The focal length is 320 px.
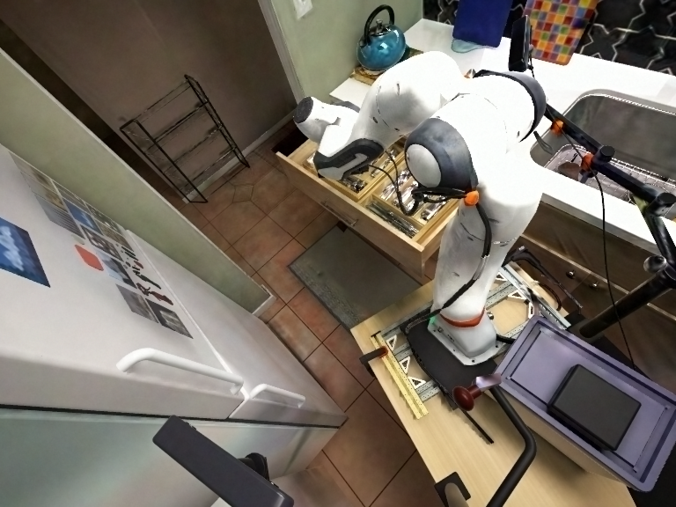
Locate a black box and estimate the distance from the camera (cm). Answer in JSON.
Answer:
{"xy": [589, 398], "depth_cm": 62.3}

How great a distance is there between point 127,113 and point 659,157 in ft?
8.901

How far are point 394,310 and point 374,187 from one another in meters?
0.510

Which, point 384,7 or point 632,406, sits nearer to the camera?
point 632,406

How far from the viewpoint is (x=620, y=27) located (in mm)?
1067

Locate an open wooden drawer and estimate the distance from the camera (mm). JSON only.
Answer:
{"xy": [373, 231], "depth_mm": 1194}

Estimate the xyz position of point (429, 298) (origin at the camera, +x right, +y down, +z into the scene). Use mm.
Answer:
(309, 154, 1078)

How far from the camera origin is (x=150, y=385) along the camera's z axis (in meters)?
0.450

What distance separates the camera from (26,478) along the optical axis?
389 mm

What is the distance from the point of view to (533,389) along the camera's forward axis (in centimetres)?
68.5

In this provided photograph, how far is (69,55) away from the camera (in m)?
1.724

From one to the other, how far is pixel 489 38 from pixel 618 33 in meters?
0.423

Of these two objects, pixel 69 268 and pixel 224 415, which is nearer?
pixel 69 268

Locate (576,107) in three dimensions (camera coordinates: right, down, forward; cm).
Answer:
(85.6, -52.4, 114.1)

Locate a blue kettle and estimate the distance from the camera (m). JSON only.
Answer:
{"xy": [382, 54], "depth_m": 1.299}

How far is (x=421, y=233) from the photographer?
1.146 metres

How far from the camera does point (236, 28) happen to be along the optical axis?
7.226 feet

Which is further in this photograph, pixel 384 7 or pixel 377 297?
pixel 377 297

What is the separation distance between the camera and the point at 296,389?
1130 mm

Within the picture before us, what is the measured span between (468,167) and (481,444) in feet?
2.571
